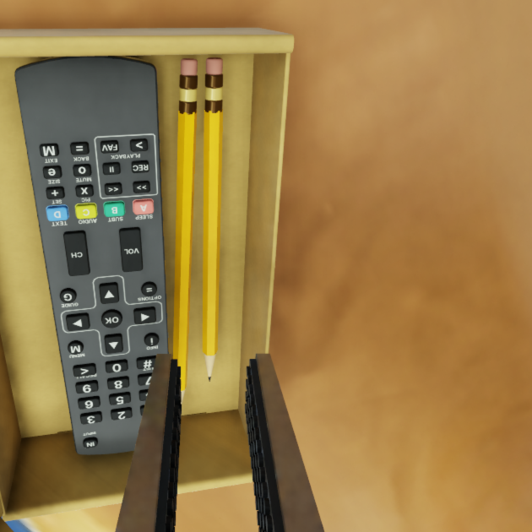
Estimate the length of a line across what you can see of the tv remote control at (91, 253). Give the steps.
True size ~ 4.8 cm
Opposite edges: (44, 261), (164, 242)
Size in the image = sqrt((164 - 44)**2 + (261 - 242)**2) = 121 px
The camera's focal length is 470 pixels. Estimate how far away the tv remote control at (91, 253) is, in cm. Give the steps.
Depth = focal length * true size / size in the image = 470 * 4.8 / 121 = 18.6 cm
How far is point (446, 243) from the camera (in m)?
0.25
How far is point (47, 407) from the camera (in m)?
0.24
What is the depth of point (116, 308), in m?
0.20
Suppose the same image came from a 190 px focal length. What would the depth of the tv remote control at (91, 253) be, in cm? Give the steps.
Depth = focal length * true size / size in the image = 190 * 4.8 / 121 = 7.5 cm
